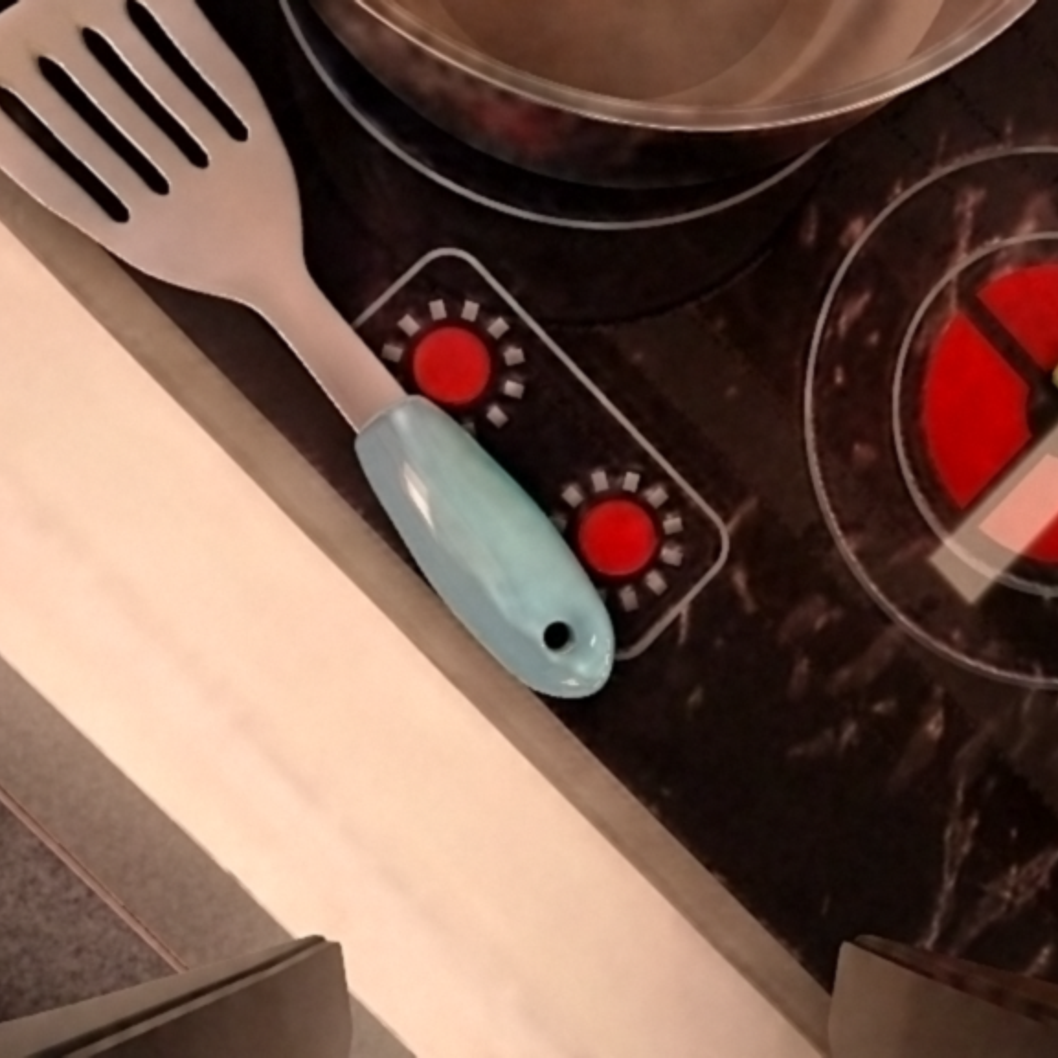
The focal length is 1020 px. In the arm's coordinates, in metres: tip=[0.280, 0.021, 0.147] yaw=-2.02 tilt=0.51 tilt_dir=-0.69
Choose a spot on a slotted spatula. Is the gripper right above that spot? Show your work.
Slotted spatula: pixel (456, 489)
Going straight down, the gripper lands at: (520, 785)
Offset right in the picture ≈ -0.010 m
Offset up in the picture ≈ 0.046 m
Picture right, in the arm's axes = (cos(yaw), sin(yaw)) = (cos(-2.02), sin(-2.02)) = (-0.434, -0.901)
Picture up, in the arm's axes = (-sin(yaw), cos(yaw)) = (0.901, -0.434)
Move = offset right · picture right + offset up · picture up = -0.010 · (-0.434, -0.901) + 0.046 · (0.901, -0.434) = (0.046, -0.011) m
New position = tip + move = (0.280, 0.021) + (0.046, -0.011) = (0.326, 0.010) m
Length of the move = √(0.046² + (-0.011)²) = 0.047 m
Lined up (within 0.02 m)? 0.047 ≥ 0.02, so no
